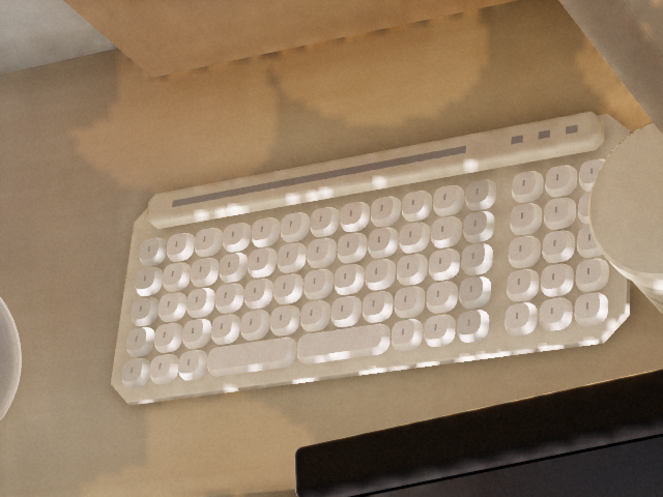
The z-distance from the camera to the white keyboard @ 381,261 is 95 centimeters.
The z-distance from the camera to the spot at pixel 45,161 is 111 centimeters.
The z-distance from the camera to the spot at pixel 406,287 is 95 centimeters.
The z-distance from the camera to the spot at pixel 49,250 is 108 centimeters.
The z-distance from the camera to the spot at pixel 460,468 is 34 centimeters.
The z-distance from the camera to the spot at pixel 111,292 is 105 centimeters.
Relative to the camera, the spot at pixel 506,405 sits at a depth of 34 centimeters.
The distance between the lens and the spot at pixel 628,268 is 78 centimeters.
